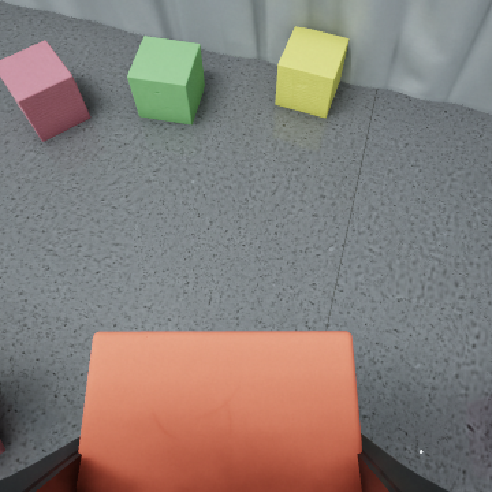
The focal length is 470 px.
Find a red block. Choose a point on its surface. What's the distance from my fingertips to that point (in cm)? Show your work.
Where the fingertips would meet: pixel (222, 430), depth ≈ 11.9 cm
Red block: pixel (49, 84), depth ≈ 40.7 cm
Ahead = object depth - fingertip depth = 40.7 - 11.9 = 28.8 cm
Right of the fingertips ≈ -16.6 cm
Down from the fingertips ≈ -18.7 cm
Straight-line distance = √(ahead² + right² + down²) = √(28.8² + (-16.6)² + (-18.7)²) = 38.1 cm
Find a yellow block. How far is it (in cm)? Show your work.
Location: (306, 82)
Opposite edges: (279, 63), (340, 79)
Apparent size = √((340 - 279)² + (79 - 63)²) = 63 px
Real size ≈ 6.0 cm
Distance = focal length × real size / apparent size = 470 × 6.0 / 63 = 44.8 cm
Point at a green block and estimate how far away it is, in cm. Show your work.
Location: (157, 63)
Opposite edges: (160, 120), (171, 39)
Apparent size = √((171 - 160)² + (120 - 39)²) = 82 px
Real size ≈ 7.3 cm
Distance = focal length × real size / apparent size = 470 × 7.3 / 82 = 41.8 cm
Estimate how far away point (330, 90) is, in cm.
42.7
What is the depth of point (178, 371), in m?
0.095
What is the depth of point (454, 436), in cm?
33.3
